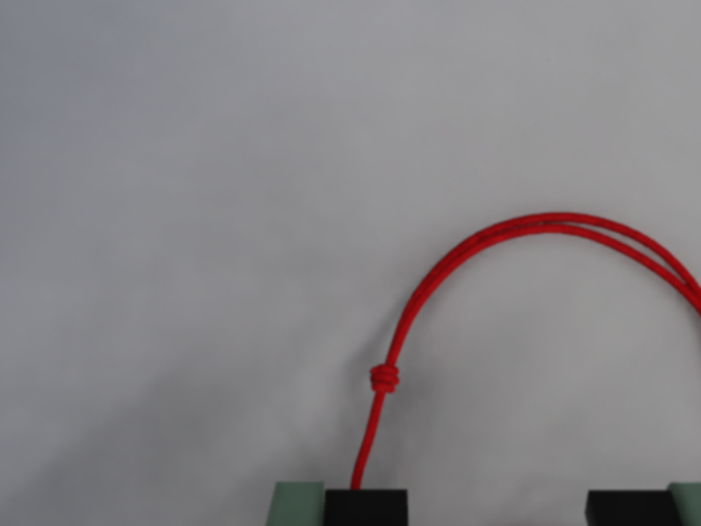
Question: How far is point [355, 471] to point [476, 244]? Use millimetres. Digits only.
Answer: 34

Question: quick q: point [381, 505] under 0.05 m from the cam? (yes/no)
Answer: no

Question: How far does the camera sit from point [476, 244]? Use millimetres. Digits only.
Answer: 129

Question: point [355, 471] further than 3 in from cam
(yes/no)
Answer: yes

